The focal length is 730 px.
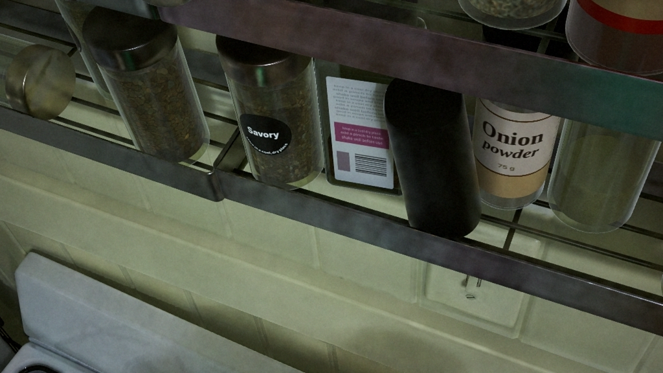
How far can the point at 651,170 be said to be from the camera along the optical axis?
37.2cm

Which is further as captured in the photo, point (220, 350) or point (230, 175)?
point (220, 350)

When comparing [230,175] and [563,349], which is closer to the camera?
[230,175]

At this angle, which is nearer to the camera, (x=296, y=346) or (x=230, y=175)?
(x=230, y=175)

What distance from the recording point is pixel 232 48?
0.330 meters

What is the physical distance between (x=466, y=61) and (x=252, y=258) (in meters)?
0.398

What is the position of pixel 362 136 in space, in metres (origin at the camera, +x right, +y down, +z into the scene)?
(0.015, -0.024, 0.356)

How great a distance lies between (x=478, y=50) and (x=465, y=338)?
1.175ft

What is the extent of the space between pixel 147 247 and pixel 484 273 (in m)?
0.404

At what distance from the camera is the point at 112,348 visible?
82.2cm

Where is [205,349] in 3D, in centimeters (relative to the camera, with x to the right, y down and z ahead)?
(-13.1, 17.0, 76.6)

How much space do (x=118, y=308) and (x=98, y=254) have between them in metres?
0.087

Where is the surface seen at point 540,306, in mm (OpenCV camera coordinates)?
(146, 84, 513)

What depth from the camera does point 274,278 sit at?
24.32 inches

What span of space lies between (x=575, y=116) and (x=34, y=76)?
0.307 metres

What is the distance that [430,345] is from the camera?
59.0 cm

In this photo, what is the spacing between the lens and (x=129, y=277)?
32.29 inches

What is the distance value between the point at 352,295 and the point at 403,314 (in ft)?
0.145

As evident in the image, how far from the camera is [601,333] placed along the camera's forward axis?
50.8 cm

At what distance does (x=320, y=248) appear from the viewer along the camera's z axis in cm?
58.1

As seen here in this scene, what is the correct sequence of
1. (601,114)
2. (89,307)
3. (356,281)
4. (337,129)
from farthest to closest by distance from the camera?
(89,307)
(356,281)
(337,129)
(601,114)

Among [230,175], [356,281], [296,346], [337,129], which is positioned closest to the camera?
[337,129]

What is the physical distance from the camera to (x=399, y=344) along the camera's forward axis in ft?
2.012
